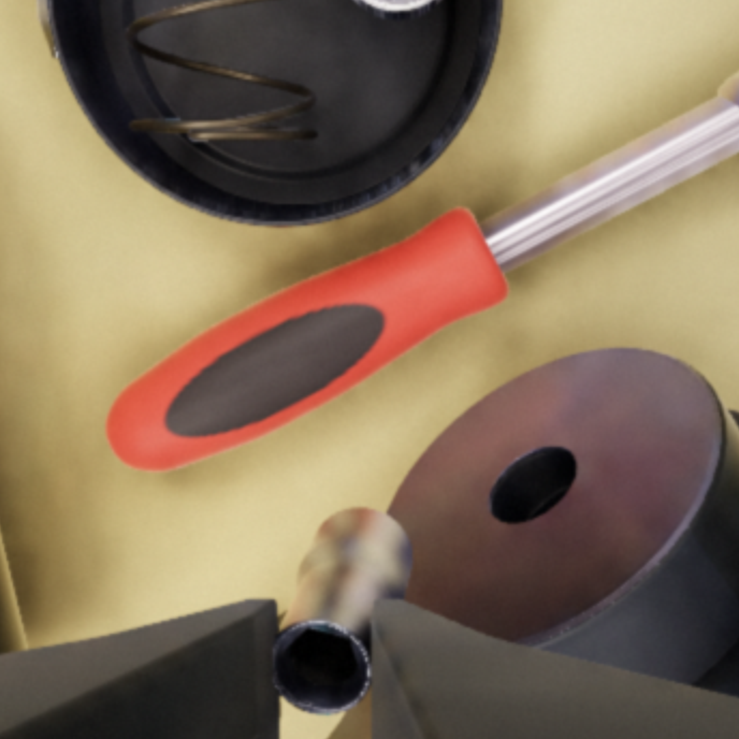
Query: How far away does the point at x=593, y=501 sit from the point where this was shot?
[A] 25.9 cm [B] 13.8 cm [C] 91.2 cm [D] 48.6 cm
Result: B
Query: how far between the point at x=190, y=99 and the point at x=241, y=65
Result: 1.0 cm
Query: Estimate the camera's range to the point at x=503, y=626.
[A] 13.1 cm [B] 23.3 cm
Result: A
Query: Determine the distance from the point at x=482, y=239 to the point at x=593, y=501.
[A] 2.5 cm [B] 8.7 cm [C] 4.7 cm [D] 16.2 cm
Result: C
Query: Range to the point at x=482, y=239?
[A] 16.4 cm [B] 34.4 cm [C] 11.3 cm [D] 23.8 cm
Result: A
